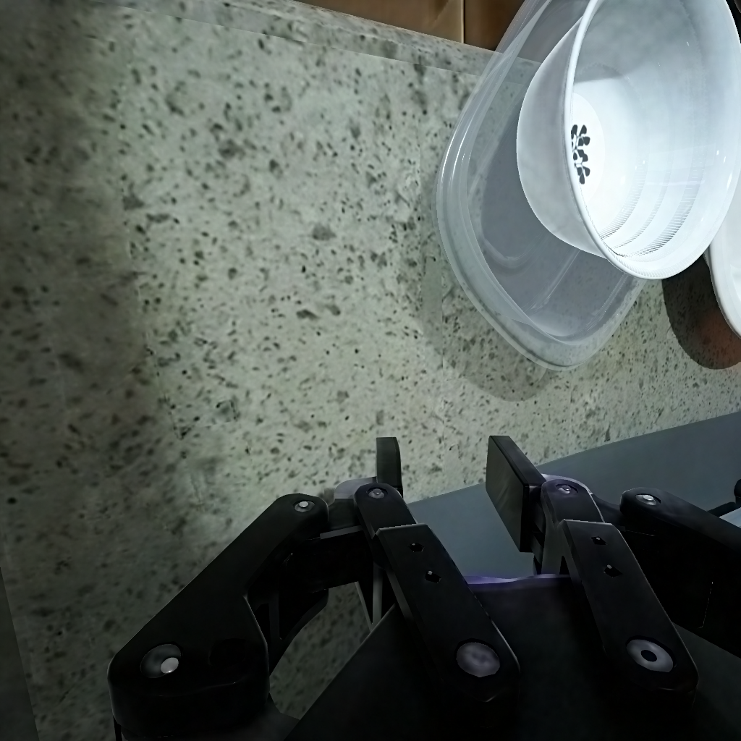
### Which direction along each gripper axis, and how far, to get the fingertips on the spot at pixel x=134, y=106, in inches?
4.4 inches left; 4.9 inches up; 2.0 inches forward

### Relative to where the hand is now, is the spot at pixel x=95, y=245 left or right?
Left

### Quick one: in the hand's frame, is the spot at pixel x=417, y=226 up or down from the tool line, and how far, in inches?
3.2 inches up

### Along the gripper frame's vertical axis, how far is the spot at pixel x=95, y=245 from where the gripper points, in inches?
2.9 inches up

